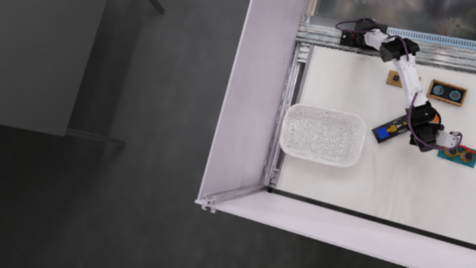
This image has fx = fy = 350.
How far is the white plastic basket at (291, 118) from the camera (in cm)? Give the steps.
Physical span ~ 35.3 cm
Edges: (281, 126), (363, 144)
Span in pixels = sqrt((363 - 281)**2 + (144 - 126)**2) = 84 px
Distance from the camera = focal length * physical span / span in pixels = 350 * 35.3 / 84 = 147.1 cm
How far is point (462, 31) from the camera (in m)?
1.526
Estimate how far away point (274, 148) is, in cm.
166.4
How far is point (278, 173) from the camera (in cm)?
160.0
